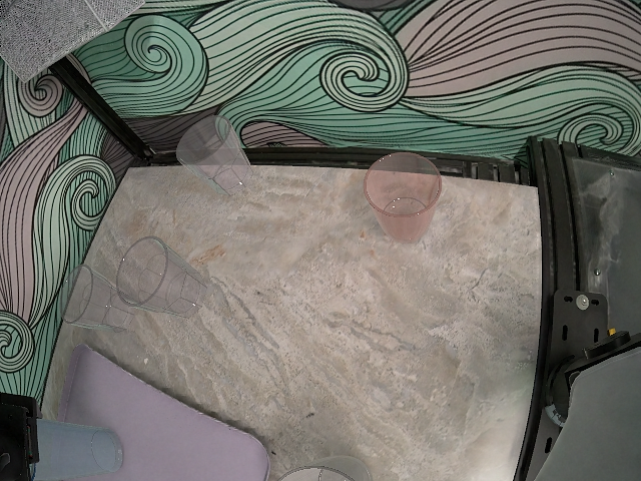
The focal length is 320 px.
Between the clear small glass at (x=196, y=151) and the clear container at (x=169, y=280), the distance is 20.2 cm.
Between the red glass at (x=398, y=184) and the point at (x=289, y=336), the distance is 20.1 cm.
Between the point at (x=260, y=148) and the point at (x=453, y=75), the distance is 34.4 cm.
Between the point at (x=256, y=182) and the point at (x=133, y=393), the distance is 33.9 cm.
Between the point at (x=132, y=114) and the point at (x=416, y=151), the distance is 52.4 cm.
In the depth comparison of the clear small glass at (x=196, y=151) and the point at (x=260, y=148), the closer one is the clear small glass at (x=196, y=151).
